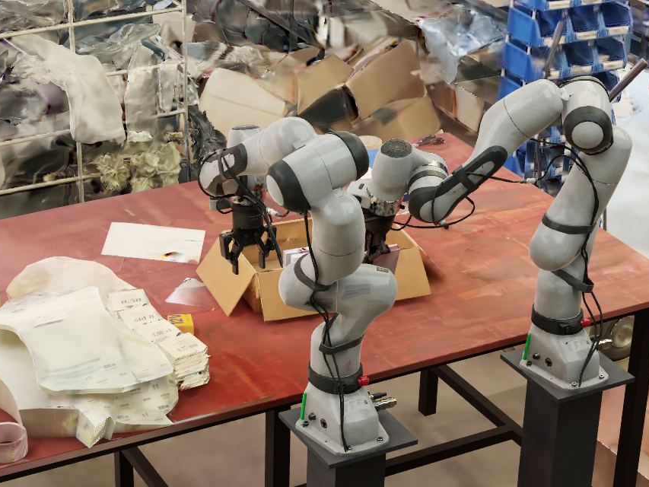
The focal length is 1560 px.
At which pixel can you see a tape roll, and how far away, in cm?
[11, 450], 334.8 cm

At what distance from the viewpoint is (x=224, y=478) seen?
508.3 cm

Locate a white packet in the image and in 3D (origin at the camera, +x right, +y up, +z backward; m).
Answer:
(119, 300), at (-0.501, -0.140, -3.817)

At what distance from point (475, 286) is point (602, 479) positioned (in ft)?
3.327

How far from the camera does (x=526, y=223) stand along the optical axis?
4.532 metres

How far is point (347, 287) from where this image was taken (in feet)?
10.955

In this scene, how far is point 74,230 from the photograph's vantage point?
173.44 inches

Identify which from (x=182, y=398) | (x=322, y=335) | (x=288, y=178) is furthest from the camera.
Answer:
(x=182, y=398)

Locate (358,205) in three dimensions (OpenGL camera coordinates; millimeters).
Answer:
(69, 76, -3164)

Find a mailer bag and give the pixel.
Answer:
(93,348)

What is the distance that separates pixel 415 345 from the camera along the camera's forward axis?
3.871 meters

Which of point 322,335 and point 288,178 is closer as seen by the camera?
point 288,178

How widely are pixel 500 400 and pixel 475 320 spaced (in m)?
1.595

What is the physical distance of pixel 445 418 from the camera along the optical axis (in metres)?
5.418

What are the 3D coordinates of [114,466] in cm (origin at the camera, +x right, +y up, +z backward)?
(-68.9, -73.3, -513.4)

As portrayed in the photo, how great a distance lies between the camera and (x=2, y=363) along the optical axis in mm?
3538

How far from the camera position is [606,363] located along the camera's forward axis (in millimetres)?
3797

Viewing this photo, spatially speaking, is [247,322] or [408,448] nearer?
[247,322]

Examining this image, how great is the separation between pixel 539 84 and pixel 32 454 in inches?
53.92

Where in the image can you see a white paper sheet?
(141, 240)

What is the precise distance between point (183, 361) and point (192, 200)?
108.0 cm
